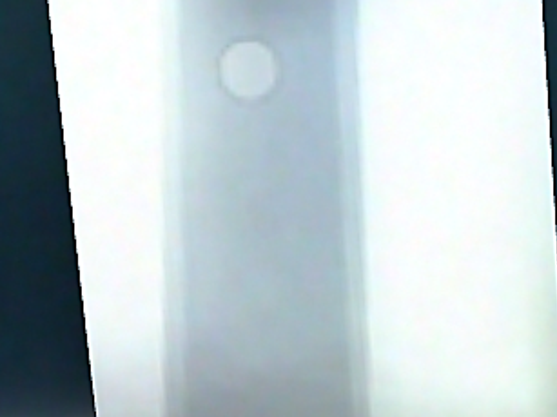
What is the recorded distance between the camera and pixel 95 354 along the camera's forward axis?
0.392 ft

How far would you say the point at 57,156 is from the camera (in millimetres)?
182

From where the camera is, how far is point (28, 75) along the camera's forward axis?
0.595 feet

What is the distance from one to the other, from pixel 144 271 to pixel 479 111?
0.036 m

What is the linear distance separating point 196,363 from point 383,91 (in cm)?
3.3

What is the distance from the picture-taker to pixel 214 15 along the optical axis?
117 millimetres

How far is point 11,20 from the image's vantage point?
0.181 m

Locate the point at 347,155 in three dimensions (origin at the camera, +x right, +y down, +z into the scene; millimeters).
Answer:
(7, -5, 117)

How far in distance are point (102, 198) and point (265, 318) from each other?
0.78 inches

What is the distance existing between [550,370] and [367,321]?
0.019 m

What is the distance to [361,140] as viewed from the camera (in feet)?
0.384

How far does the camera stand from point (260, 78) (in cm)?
11.7

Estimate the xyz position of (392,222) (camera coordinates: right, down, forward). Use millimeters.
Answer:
(11, 1, 118)

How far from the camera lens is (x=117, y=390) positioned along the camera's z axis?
120 mm

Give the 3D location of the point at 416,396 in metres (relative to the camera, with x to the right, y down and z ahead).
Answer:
(0.014, 0.019, 0.118)

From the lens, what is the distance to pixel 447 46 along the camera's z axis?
4.58 inches
